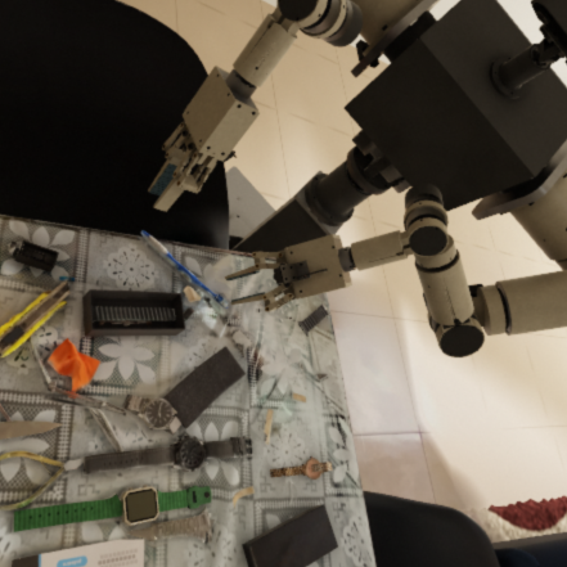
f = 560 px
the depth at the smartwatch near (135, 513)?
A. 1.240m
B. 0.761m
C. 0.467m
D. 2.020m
B
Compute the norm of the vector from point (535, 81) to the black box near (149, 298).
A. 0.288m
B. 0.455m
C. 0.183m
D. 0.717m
D
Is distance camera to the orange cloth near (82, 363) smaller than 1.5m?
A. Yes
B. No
A
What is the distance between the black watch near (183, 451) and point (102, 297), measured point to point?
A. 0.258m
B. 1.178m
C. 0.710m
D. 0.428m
A
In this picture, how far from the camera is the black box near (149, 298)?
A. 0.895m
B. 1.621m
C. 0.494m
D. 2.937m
A
